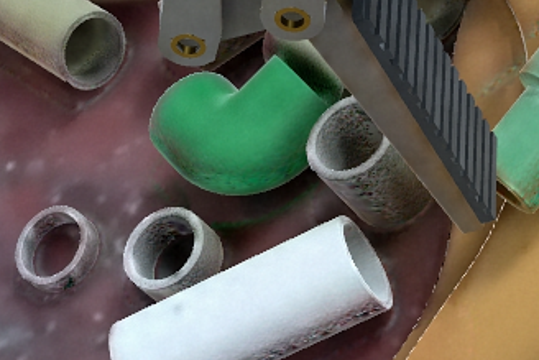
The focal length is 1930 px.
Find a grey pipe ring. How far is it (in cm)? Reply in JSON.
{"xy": [158, 237], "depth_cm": 52.9}
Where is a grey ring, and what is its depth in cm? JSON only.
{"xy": [86, 253], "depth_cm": 53.8}
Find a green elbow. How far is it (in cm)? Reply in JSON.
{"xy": [283, 114], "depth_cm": 50.2}
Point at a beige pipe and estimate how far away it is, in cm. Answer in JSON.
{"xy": [41, 17], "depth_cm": 55.5}
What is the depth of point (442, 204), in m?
0.369
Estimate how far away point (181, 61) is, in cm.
32.9
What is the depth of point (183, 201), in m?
0.538
